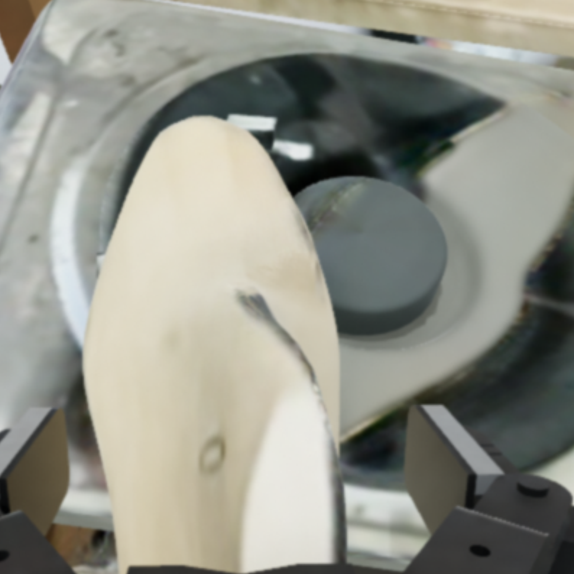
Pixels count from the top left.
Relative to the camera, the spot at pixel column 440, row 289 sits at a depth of 29.6 centimetres.
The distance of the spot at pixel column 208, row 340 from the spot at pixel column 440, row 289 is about 17.3 centimetres.
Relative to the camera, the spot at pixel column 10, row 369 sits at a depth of 20.9 centimetres.
